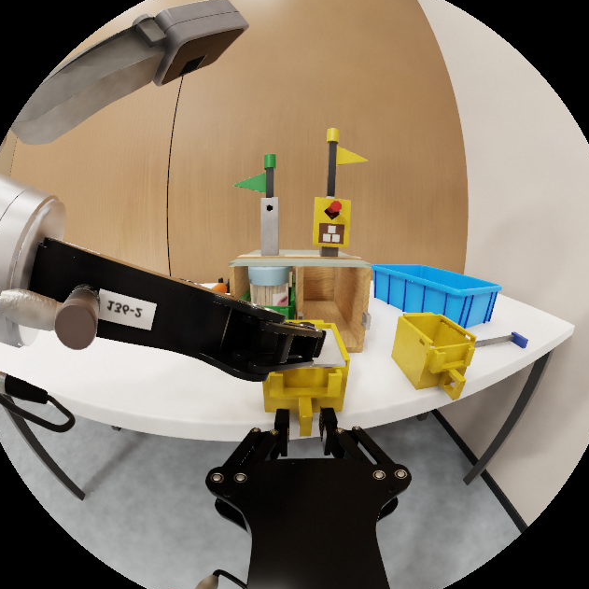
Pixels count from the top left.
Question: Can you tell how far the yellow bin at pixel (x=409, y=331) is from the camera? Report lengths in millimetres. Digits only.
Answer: 198

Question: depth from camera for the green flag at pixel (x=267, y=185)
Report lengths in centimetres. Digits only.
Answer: 24.3

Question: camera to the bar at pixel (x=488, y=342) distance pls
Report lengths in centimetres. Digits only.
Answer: 23.0

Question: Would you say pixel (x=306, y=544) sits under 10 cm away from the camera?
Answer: Yes

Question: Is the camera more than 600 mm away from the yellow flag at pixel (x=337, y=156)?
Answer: No

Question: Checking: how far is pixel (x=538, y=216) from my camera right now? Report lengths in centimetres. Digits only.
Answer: 33.9

